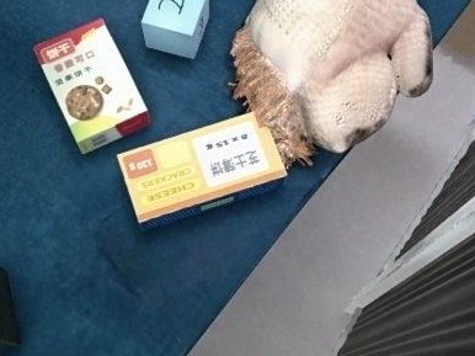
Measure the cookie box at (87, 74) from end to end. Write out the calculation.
True size ≈ 15.6 cm
Opposite edges: (68, 32), (117, 138)
Size in pixels = √((117 − 68)² + (138 − 32)²) = 117 px
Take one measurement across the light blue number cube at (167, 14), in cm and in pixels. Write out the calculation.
True size ≈ 8.8 cm
Opposite edges: (145, 9), (205, 25)
Size in pixels = √((205 − 145)² + (25 − 9)²) = 62 px
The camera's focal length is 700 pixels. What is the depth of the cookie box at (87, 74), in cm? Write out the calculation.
Depth = focal length × true size ÷ size in pixels = 700 × 15.6 ÷ 117 = 93.3 cm
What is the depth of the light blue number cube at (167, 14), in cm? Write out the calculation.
Depth = focal length × true size ÷ size in pixels = 700 × 8.8 ÷ 62 = 99.4 cm
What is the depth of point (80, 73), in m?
0.916
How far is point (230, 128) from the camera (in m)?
0.902
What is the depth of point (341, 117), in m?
0.878
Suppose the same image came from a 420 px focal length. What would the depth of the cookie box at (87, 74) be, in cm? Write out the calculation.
Depth = focal length × true size ÷ size in pixels = 420 × 15.6 ÷ 117 = 56.0 cm
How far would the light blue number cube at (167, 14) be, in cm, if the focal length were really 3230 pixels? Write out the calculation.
Depth = focal length × true size ÷ size in pixels = 3230 × 8.8 ÷ 62 = 458.5 cm
